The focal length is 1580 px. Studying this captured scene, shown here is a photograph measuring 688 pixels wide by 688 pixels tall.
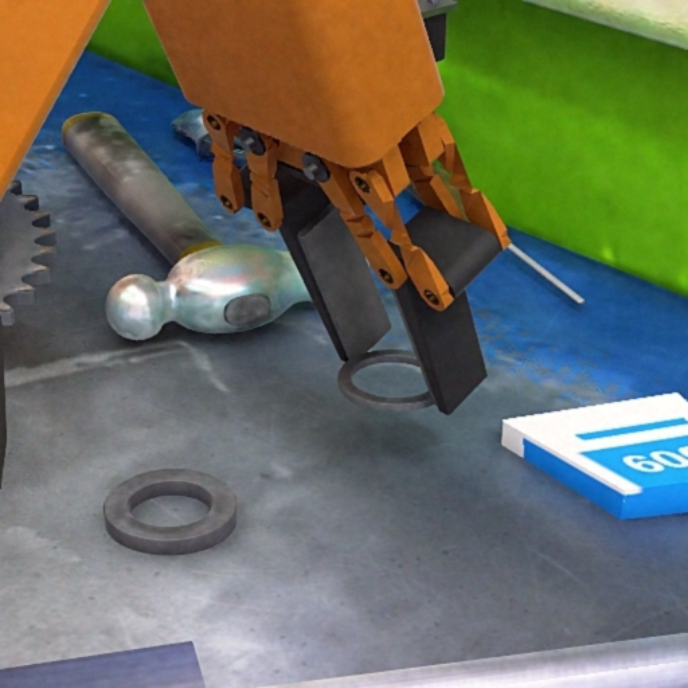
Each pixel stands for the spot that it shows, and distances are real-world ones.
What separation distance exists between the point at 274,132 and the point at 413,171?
0.162 ft

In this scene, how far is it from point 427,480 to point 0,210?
184 millimetres

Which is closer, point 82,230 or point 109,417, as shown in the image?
point 109,417

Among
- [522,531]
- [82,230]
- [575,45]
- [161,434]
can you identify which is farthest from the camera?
[82,230]

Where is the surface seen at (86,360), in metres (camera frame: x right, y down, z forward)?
(-0.102, 0.007, 0.625)

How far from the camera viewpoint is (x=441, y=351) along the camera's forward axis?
514 mm

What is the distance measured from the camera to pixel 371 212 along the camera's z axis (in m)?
0.757

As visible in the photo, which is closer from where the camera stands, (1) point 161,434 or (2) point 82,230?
(1) point 161,434

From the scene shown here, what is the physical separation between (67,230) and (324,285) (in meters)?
0.233

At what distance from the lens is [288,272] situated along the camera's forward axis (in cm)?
64.7

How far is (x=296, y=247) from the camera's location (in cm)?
52.6

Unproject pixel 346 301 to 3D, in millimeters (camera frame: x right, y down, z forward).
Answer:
(1, -15, 546)

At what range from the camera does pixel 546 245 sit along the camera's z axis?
72.9 cm

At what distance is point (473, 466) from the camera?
56.4 cm

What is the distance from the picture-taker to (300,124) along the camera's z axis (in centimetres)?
44.3

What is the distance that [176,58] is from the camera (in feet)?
1.541

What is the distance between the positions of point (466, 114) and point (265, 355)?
183mm
